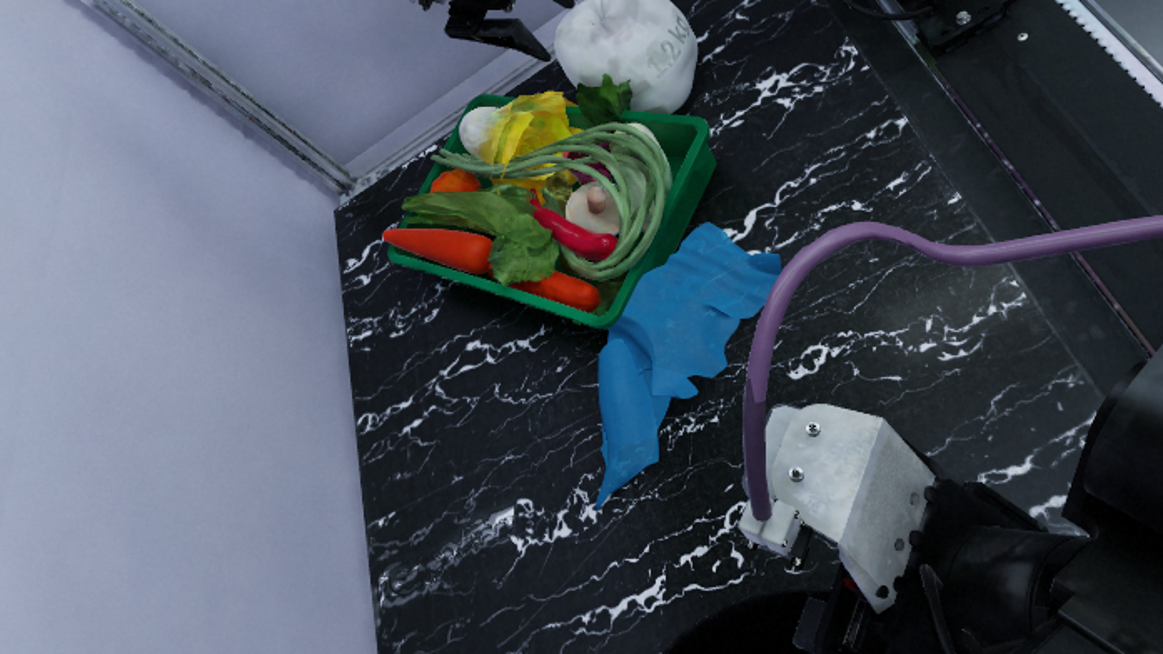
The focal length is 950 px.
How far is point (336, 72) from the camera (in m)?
1.338
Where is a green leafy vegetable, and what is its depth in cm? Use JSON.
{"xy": [486, 221], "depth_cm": 108.2}
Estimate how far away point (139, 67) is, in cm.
121.4
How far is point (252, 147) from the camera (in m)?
1.356
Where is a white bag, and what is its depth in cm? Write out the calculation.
Pixel: (594, 34)
Edges: (563, 18), (693, 72)
Size in the image = sqrt((693 - 563)^2 + (72 - 18)^2) = 141 px
Actual size ≈ 15.9 cm
Distance = focal length * actual size / size in the image = 950 * 15.9 / 141 = 107.1 cm
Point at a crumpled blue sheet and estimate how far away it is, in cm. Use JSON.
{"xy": [688, 341], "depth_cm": 91.0}
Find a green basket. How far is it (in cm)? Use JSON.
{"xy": [681, 134], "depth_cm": 100.7}
